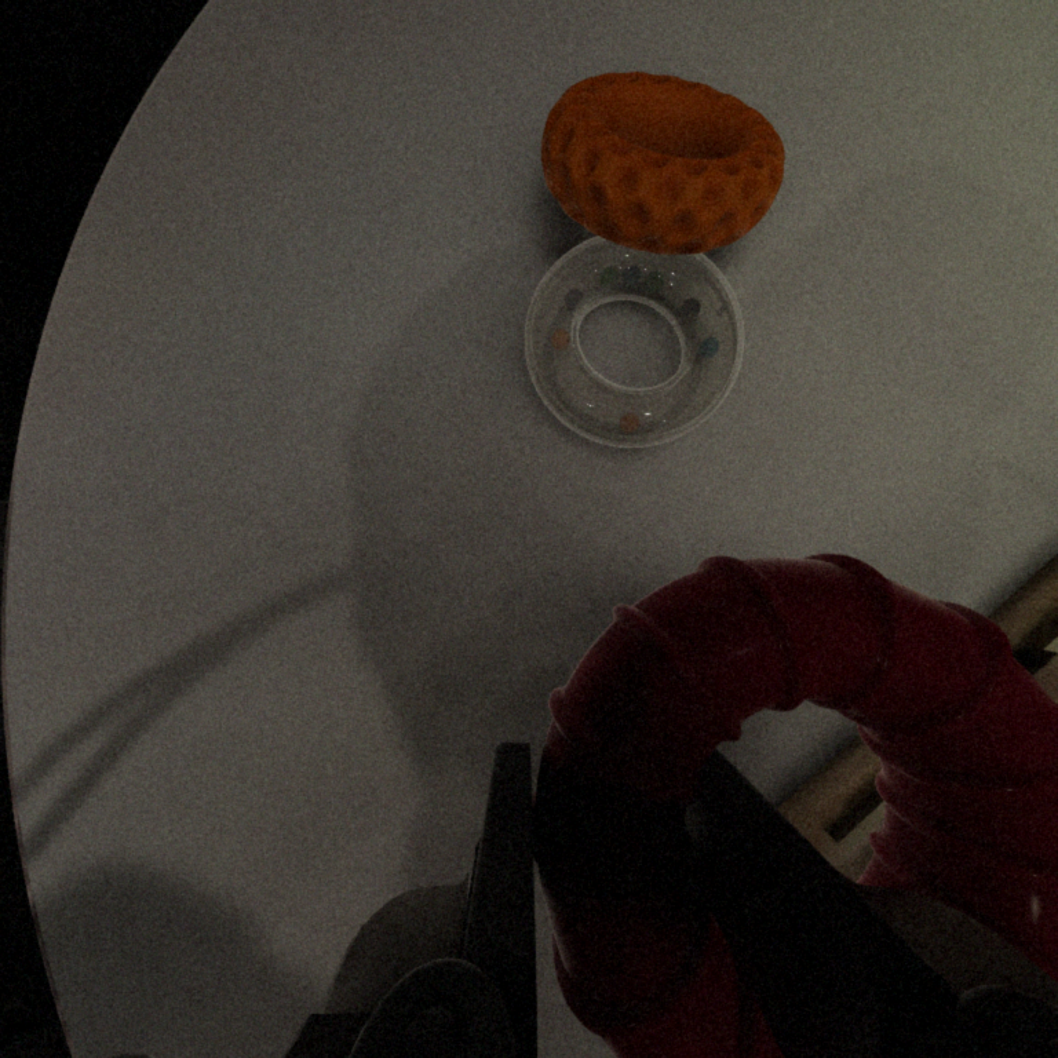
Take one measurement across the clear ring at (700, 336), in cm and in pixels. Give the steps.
Real size: about 7.9 cm
Edges: (525, 327), (740, 364)
Size in pixels = sqrt((740 - 525)^2 + (364 - 327)^2) = 218 px
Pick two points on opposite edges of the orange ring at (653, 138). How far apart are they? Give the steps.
Real size: about 8.1 cm
Edges: (542, 134), (776, 193)
Size in pixels = sqrt((776 - 542)^2 + (193 - 134)^2) = 241 px
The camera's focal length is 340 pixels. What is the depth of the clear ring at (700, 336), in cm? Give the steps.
Depth = focal length * real size / size in pixels = 340 * 7.9 / 218 = 12.3 cm
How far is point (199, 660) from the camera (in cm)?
12.7
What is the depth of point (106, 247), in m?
0.142
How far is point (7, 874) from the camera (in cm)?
20.5
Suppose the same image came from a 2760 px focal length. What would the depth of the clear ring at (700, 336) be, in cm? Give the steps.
Depth = focal length * real size / size in pixels = 2760 * 7.9 / 218 = 100.0 cm
